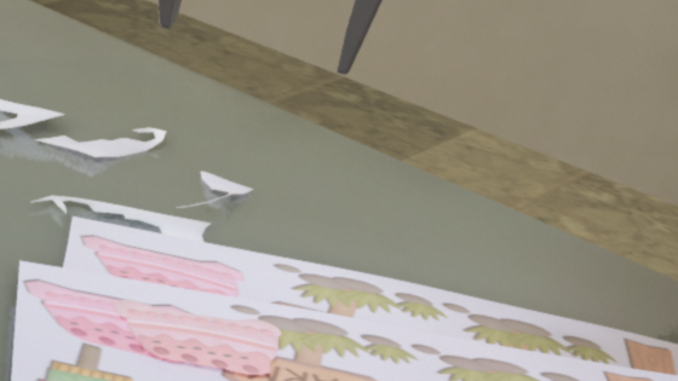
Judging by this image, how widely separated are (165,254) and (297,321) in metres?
0.052

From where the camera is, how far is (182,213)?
72.0 cm

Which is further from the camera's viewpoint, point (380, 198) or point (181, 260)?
point (380, 198)

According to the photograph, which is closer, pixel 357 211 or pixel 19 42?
pixel 357 211

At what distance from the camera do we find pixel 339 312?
2.174ft

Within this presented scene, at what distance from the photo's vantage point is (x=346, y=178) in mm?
786

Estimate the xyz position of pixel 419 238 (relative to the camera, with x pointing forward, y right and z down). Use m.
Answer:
(0.748, 0.026, 0.016)

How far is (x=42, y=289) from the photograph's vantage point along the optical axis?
2.043ft

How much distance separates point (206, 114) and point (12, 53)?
0.074 m

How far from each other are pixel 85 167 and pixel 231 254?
7.7 centimetres

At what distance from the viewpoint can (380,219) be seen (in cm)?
75.6

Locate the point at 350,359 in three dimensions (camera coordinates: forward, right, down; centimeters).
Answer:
(62.9, 0.3, 4.6)

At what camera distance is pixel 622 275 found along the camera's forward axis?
0.761 m

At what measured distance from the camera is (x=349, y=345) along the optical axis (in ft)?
2.091

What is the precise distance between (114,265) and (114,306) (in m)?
0.035

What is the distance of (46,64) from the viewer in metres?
0.824

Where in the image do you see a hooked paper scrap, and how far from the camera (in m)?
(133, 148), 0.762 m

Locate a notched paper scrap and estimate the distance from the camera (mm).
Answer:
(179, 230), 701 mm

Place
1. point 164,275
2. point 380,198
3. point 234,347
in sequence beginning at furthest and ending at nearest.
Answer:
point 380,198
point 164,275
point 234,347
